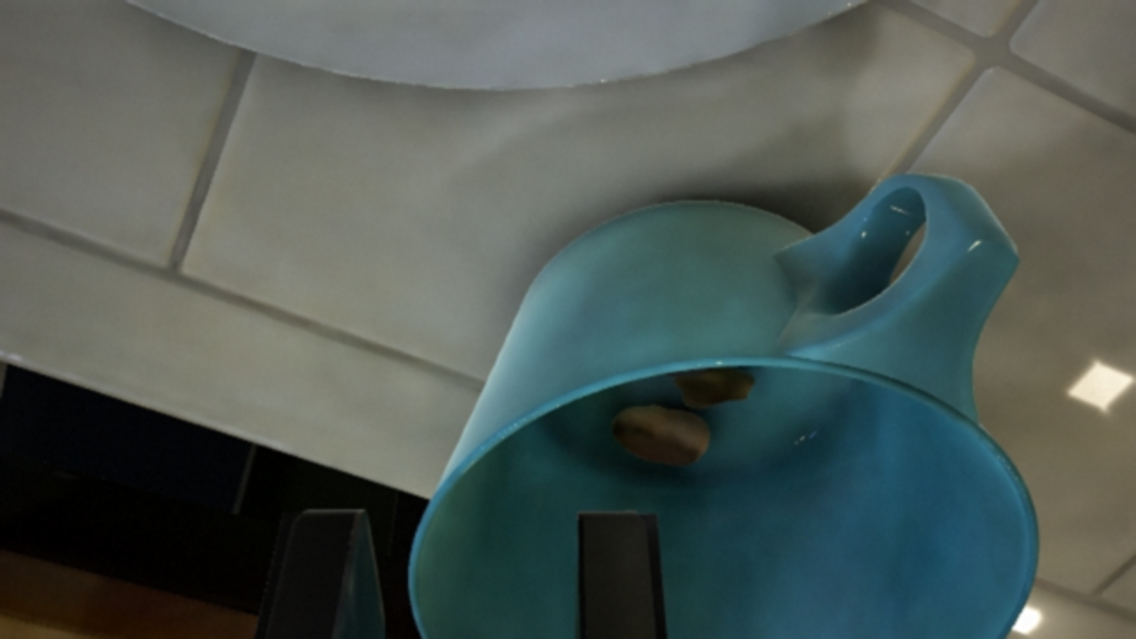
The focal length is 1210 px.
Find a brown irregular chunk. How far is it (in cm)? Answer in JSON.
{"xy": [719, 382], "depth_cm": 23.1}
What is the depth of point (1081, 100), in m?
0.208
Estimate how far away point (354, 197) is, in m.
0.219
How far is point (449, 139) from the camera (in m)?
0.212
